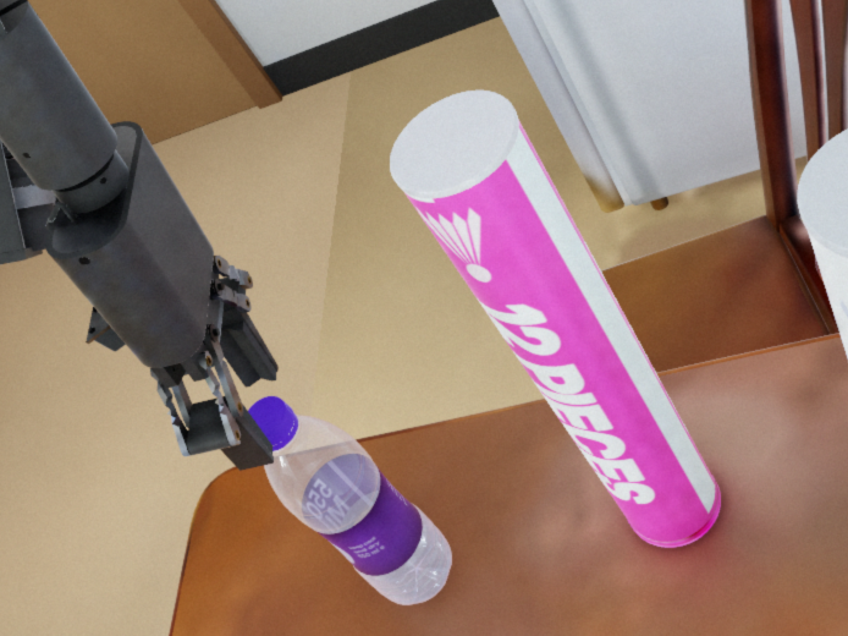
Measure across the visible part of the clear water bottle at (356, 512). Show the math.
Real span ≈ 5.8 cm
Edge pixels: (328, 541), (388, 481)
Span in the image = √((388 − 328)² + (541 − 481)²) = 85 px
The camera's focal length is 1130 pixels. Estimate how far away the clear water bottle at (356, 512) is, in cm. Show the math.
Distance from the camera = focal length × real span ÷ span in the image = 1130 × 5.8 ÷ 85 = 77.1 cm
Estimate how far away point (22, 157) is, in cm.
53.1
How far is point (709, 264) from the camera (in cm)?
140.2
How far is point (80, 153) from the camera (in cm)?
53.4
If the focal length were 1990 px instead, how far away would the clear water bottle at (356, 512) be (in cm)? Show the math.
Distance from the camera = focal length × real span ÷ span in the image = 1990 × 5.8 ÷ 85 = 135.8 cm
